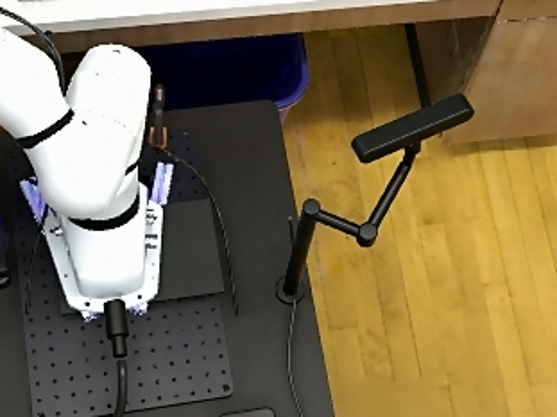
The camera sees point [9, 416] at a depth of 2.29 m.
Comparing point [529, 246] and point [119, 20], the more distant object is point [529, 246].
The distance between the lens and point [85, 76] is 2.05 m.
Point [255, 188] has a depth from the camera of 2.46 m.
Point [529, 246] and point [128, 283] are 1.30 m apart.
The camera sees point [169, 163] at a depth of 2.45 m.
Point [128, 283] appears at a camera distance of 2.29 m.
